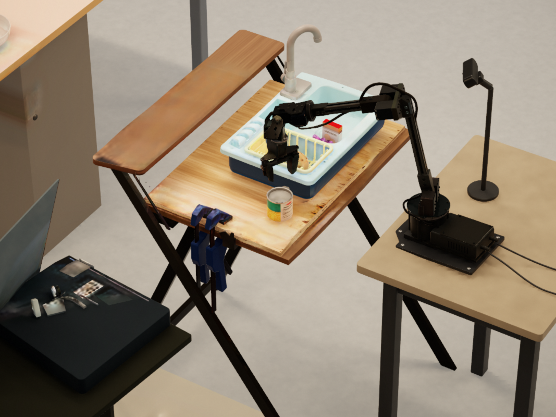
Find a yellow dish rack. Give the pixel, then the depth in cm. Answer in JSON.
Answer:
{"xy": [331, 147], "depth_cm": 459.0}

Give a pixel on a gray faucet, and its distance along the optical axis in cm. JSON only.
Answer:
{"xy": [289, 70], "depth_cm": 473.5}

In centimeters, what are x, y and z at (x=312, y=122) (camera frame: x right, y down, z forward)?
(8.5, -21.2, 478.4)

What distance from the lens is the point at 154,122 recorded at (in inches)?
183.67

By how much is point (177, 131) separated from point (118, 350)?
2.125 feet

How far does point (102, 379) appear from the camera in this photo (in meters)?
4.222

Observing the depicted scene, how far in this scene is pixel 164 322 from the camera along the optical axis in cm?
434.0

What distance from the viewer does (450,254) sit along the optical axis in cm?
443.3

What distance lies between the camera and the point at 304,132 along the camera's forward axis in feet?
15.593

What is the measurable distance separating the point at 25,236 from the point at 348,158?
0.864 meters

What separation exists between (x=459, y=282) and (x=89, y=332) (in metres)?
0.840

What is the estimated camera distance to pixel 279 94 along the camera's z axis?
15.685 ft

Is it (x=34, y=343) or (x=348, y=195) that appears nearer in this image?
(x=34, y=343)

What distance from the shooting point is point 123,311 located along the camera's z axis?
4.337 m

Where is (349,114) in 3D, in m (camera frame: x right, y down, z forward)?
(0.178, -0.233, 4.810)

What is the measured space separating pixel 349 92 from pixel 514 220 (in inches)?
21.54

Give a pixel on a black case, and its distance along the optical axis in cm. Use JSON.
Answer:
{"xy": [97, 328], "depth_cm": 429.3}

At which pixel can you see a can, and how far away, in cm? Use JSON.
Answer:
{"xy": [282, 215], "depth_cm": 449.8}

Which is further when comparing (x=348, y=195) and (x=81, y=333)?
(x=348, y=195)

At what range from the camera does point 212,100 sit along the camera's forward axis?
4737mm

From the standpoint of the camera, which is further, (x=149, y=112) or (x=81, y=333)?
(x=149, y=112)
